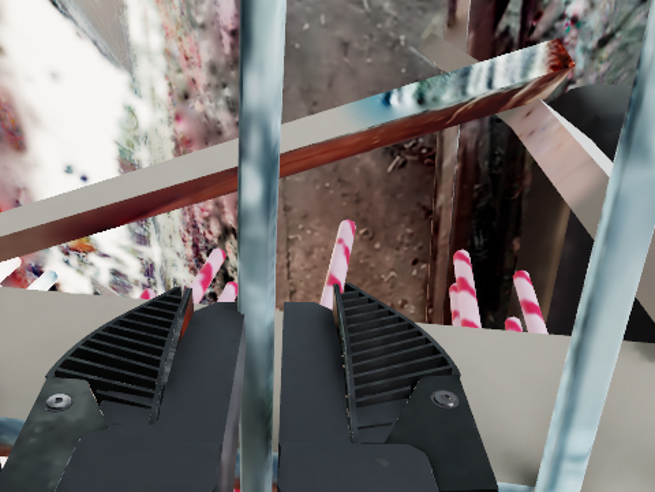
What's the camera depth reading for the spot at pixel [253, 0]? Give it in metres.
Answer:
0.135
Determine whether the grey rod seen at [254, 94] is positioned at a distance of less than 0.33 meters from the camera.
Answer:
yep
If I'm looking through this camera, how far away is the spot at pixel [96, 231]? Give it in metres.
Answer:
0.316
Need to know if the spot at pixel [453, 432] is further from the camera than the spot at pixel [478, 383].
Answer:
nope
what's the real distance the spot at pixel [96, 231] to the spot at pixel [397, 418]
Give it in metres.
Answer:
0.233
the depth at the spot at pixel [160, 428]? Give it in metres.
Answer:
0.121
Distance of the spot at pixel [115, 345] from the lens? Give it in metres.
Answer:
0.143
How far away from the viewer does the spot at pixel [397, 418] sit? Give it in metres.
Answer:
0.126
